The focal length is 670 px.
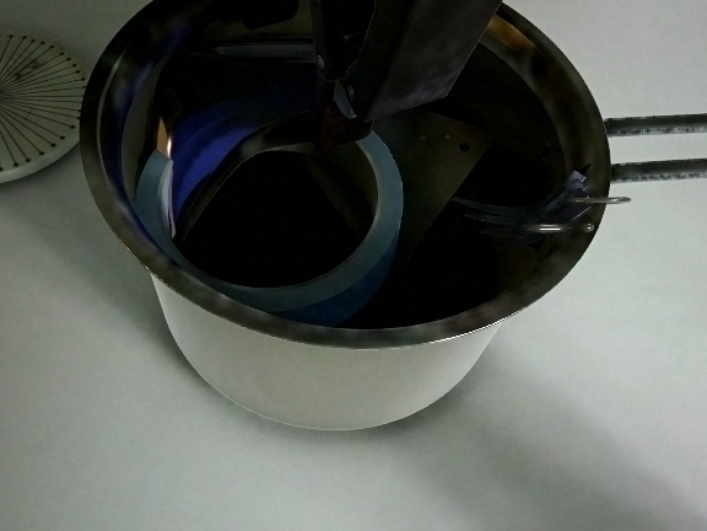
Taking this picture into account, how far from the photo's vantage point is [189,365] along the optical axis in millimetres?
282

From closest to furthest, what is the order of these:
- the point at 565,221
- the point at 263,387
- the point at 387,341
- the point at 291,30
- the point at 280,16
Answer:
the point at 387,341 → the point at 565,221 → the point at 263,387 → the point at 280,16 → the point at 291,30

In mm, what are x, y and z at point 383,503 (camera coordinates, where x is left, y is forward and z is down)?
(-12, 260, 92)

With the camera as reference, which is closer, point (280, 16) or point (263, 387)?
point (263, 387)

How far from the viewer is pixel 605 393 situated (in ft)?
0.964

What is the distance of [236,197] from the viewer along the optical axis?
27.7 centimetres

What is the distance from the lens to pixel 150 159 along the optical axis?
244mm

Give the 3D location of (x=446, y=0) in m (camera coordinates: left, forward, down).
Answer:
(-0.019, 0.139, -0.055)

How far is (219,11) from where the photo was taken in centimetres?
25.7

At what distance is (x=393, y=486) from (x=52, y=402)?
13.9 centimetres

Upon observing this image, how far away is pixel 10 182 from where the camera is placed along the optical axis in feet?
1.056

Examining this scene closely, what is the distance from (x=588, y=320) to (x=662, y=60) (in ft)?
0.672

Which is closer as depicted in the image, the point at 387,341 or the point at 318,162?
the point at 387,341

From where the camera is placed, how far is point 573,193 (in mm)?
212

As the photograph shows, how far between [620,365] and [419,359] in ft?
0.440

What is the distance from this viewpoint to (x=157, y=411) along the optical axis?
270 millimetres

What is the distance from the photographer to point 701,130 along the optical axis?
0.242 meters

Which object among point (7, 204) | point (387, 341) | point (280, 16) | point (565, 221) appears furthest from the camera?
point (7, 204)

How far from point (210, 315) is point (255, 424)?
0.082 meters

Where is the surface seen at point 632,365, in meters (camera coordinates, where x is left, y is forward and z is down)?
(-0.126, 0.303, 0.045)

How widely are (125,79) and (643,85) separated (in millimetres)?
313

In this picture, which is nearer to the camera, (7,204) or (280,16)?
(280,16)
